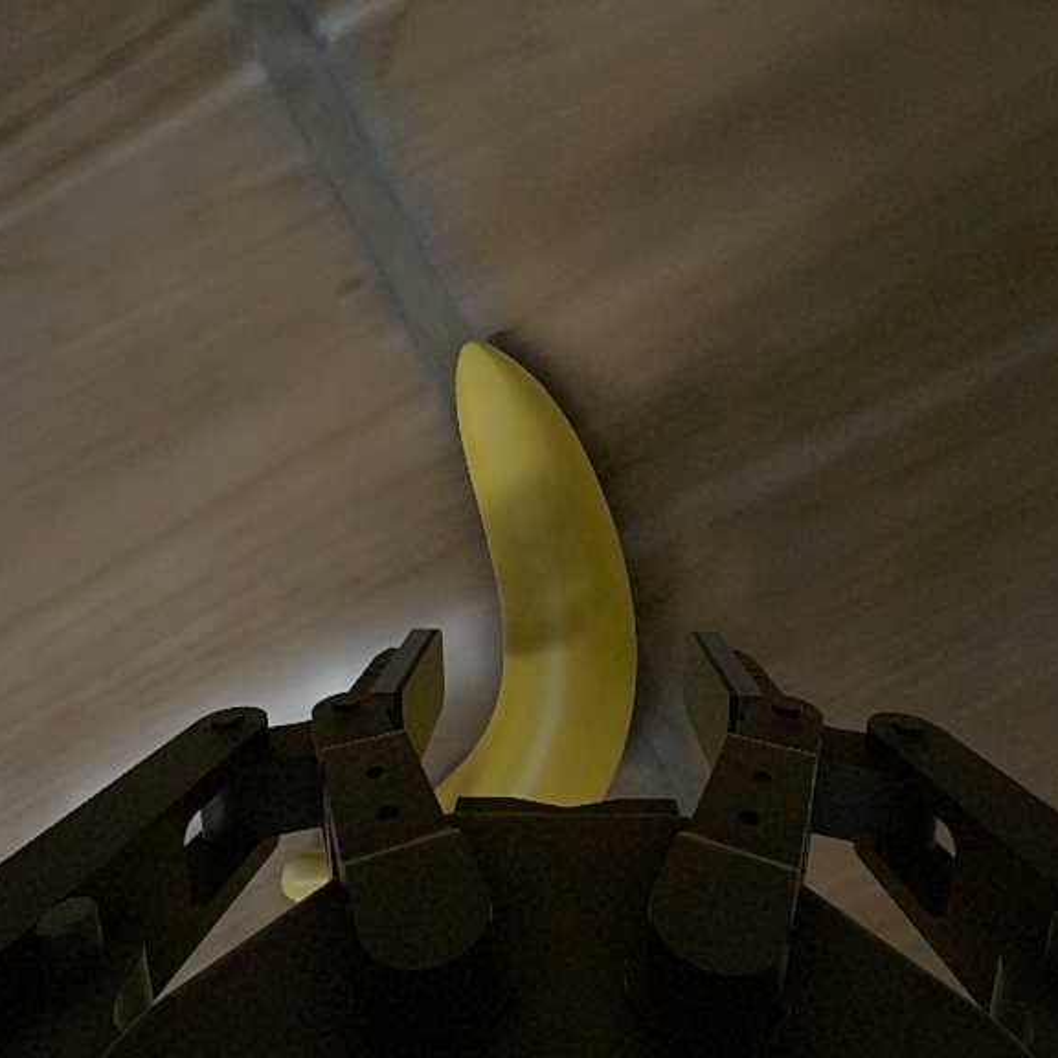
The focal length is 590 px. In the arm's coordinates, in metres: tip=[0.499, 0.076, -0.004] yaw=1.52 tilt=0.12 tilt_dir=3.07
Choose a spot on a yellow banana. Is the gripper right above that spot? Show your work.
Yellow banana: at (542, 472)
Where the gripper would land: (562, 634)
Gap right in the image ≈ -0.005 m
Gap up in the image ≈ 0.049 m
Image right, in the arm's axes = (cos(yaw), sin(yaw)) = (cos(1.52), sin(1.52)) = (0.051, 0.999)
Image up, in the arm's axes = (-sin(yaw), cos(yaw)) = (-0.999, 0.051)
Move = gap right × image right + gap up × image up = -0.005 × (0.051, 0.999) + 0.049 × (-0.999, 0.051) = (-0.049, -0.002) m
Target = tip + move = (0.499, 0.076) + (-0.049, -0.002) = (0.450, 0.074) m
Length of the move = √((-0.049)² + (-0.002)²) = 0.049 m
Lined up (within 0.02 m)? 0.049 ≥ 0.02, so no
